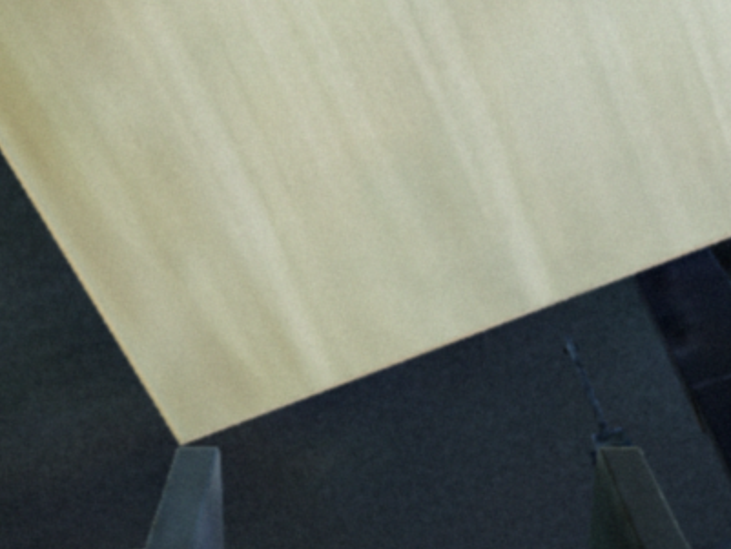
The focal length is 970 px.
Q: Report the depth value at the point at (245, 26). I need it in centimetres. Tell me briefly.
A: The camera sees the point at (245, 26) at a depth of 52 cm.
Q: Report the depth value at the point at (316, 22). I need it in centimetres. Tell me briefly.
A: The camera sees the point at (316, 22) at a depth of 51 cm.
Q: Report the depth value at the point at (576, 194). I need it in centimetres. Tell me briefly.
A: The camera sees the point at (576, 194) at a depth of 54 cm.
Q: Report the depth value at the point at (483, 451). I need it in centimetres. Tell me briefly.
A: The camera sees the point at (483, 451) at a depth of 148 cm.
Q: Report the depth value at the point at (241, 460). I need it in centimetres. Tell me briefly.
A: The camera sees the point at (241, 460) at a depth of 152 cm.
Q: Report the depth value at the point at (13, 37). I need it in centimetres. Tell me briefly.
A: The camera sees the point at (13, 37) at a depth of 53 cm.
